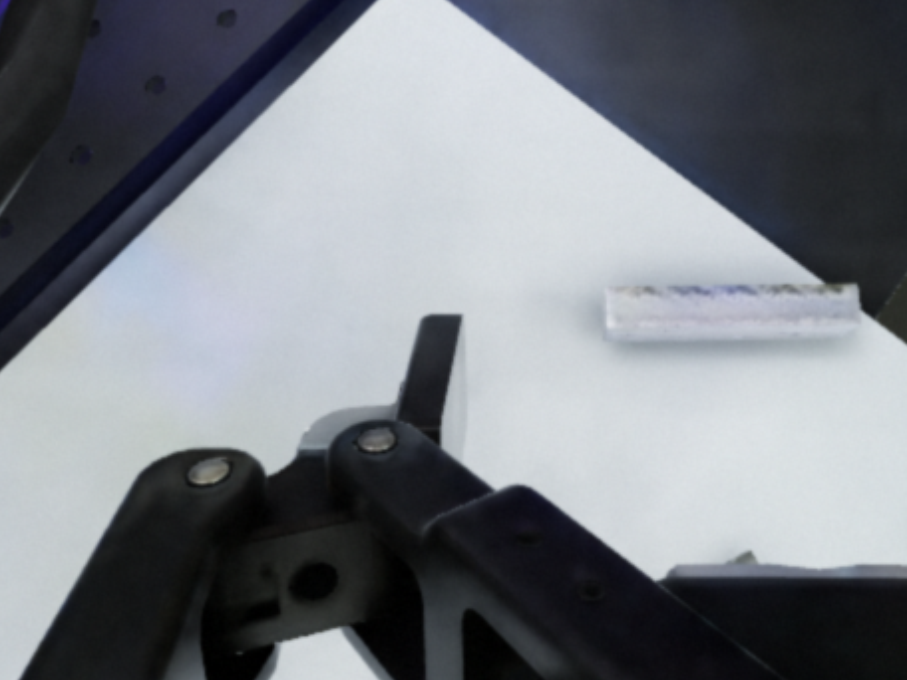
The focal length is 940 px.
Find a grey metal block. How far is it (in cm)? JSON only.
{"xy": [687, 305], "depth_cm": 21.8}
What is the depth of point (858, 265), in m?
0.24
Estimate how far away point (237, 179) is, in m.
0.24
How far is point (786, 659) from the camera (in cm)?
8.3
